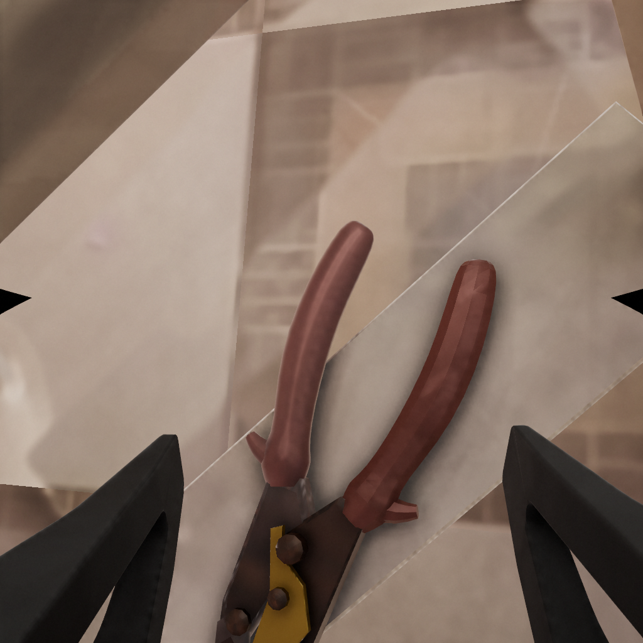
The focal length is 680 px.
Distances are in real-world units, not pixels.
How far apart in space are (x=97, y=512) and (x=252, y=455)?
193mm

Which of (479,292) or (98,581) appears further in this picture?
(479,292)

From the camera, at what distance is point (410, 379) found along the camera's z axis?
273 millimetres

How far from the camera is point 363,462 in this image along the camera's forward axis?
0.891 feet

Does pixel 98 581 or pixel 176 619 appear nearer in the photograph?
pixel 98 581

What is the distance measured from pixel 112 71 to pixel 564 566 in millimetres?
106

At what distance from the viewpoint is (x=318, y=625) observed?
25.1 cm

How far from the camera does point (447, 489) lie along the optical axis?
0.854 ft

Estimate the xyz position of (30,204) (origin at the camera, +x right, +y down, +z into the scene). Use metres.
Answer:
(-0.045, -0.018, 0.105)

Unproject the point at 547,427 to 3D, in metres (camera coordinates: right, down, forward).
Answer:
(0.085, 0.040, 0.254)

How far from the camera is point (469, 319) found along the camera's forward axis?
0.253m

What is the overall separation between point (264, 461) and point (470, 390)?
0.281 ft

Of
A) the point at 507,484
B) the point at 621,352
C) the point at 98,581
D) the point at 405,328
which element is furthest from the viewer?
the point at 405,328

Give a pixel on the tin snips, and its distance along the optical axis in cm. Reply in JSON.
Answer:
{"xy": [284, 567], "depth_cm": 25.4}

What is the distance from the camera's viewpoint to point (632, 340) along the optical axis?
25.1 centimetres

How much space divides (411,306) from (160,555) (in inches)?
7.05

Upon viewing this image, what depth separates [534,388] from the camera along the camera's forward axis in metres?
0.258

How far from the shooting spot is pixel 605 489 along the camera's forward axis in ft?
0.319
